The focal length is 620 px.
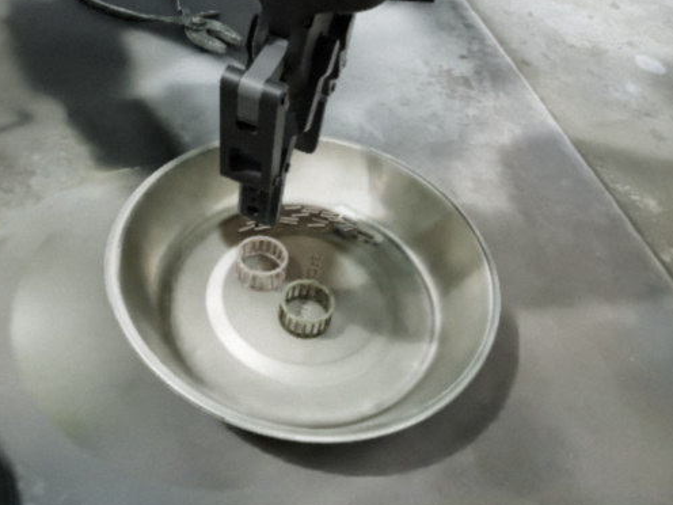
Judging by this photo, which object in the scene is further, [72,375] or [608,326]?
[608,326]

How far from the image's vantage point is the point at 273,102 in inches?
9.35

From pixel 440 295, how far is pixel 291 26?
0.230 meters

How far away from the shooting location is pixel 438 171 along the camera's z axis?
52.5 cm

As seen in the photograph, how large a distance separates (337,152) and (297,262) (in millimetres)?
91

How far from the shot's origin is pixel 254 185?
10.94 inches

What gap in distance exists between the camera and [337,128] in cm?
54.0

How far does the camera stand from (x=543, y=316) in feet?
1.428

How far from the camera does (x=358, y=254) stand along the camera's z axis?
17.14 inches

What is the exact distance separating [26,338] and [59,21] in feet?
1.166

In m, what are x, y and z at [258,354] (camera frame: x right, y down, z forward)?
(-0.046, 0.061, 0.367)

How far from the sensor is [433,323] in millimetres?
410

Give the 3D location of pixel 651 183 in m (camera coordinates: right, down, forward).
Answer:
(0.291, -0.063, 0.568)

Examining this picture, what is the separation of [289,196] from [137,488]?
231 millimetres

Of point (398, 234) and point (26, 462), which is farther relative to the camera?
point (398, 234)

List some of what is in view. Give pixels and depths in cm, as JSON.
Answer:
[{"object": "grey metal pliers", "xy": [189, 22], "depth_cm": 58.9}, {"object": "needle roller cage ring", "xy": [242, 265], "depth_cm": 38.6}, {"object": "metal bowl", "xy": [335, 382], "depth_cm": 36.8}]

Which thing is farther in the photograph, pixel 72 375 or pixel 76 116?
pixel 76 116

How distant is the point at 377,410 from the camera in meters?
0.359
